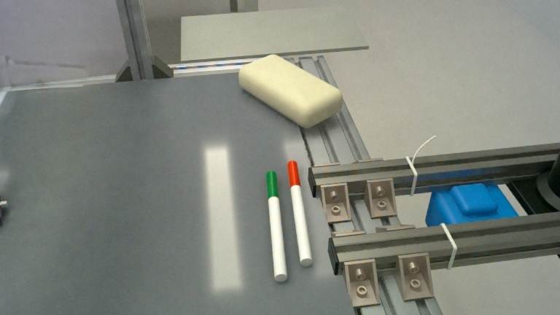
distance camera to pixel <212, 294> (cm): 45
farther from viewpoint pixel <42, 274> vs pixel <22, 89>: pixel <22, 89>
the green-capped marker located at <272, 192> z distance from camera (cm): 54
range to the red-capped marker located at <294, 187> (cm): 54
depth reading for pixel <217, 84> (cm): 73
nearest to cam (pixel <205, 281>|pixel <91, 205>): pixel <205, 281>
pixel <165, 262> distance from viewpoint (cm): 48
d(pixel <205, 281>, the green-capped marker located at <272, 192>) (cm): 12
